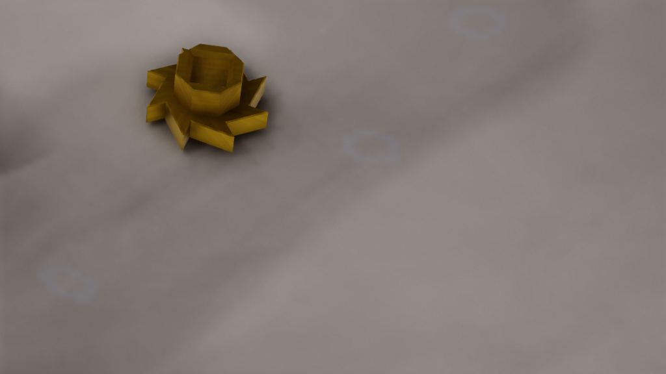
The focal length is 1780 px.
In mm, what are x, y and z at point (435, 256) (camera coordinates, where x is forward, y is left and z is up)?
(416, -24, -16)

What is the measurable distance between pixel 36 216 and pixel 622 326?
137 mm

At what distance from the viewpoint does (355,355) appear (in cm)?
39.5

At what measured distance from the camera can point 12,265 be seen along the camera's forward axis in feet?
1.309

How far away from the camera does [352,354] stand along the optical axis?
39.5cm

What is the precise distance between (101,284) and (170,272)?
0.016m

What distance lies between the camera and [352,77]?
0.451 m

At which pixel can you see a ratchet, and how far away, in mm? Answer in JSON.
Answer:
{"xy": [216, 100], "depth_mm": 423}

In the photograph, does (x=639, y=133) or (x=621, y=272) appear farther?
(x=639, y=133)

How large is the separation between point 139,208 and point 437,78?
0.089 metres

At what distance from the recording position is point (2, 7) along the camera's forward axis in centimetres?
45.1

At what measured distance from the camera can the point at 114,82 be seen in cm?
43.9

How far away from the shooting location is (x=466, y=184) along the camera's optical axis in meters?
0.432

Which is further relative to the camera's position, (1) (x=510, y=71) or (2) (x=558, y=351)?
(1) (x=510, y=71)

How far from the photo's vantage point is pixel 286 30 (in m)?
0.459

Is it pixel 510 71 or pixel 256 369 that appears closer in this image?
pixel 256 369

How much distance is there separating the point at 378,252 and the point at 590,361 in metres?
0.055

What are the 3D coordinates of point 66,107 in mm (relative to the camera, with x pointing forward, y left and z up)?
(432, 65, 19)
